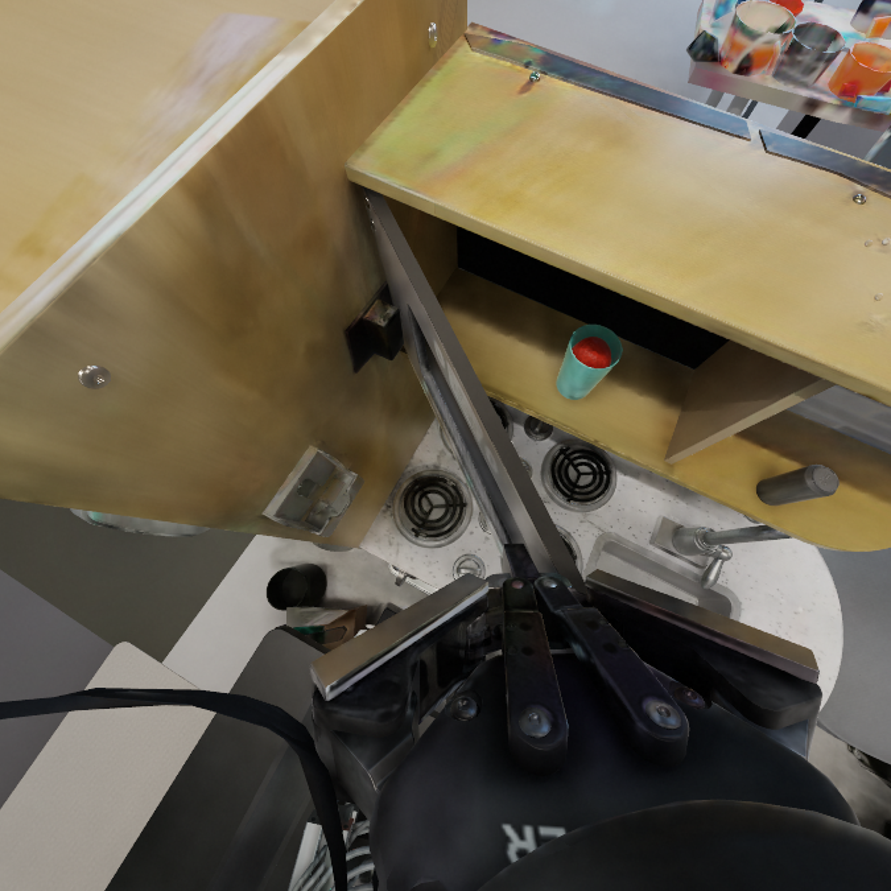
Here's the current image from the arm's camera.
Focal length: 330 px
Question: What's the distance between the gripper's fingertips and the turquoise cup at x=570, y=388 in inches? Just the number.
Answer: 9

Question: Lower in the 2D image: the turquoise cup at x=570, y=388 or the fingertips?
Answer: the fingertips

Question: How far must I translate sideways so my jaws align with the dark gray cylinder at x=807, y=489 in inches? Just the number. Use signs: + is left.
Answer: -11

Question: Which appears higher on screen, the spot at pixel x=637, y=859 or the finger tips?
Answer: the finger tips

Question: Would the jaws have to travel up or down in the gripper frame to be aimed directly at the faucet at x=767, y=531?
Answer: down

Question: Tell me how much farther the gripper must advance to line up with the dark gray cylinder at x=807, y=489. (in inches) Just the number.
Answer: 4

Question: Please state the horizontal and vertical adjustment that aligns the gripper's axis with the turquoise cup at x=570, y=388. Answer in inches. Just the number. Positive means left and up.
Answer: (-3, +4)

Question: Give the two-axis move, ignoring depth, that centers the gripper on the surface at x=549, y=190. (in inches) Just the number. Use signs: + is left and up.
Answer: (-1, +8)

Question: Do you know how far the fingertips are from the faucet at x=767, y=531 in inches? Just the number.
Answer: 16

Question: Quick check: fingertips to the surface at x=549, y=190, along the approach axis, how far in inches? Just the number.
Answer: 3

